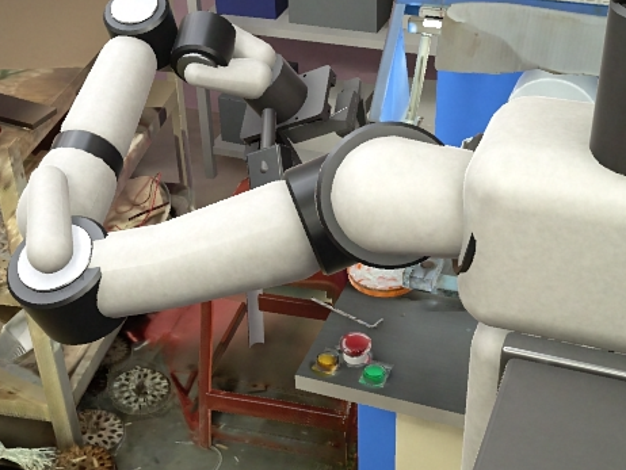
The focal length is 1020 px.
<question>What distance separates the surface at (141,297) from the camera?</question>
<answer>~77.5 cm.</answer>
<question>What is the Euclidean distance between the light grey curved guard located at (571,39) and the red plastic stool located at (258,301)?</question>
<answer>~132.2 cm.</answer>
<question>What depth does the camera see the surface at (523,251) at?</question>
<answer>~61.4 cm.</answer>
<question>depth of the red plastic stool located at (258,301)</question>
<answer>~247.5 cm.</answer>
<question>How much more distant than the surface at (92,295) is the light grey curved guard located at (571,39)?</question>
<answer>~53.3 cm.</answer>
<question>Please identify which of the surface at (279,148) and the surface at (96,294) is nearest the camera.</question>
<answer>The surface at (96,294).</answer>
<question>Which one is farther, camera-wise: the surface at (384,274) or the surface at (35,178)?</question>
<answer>The surface at (384,274).</answer>
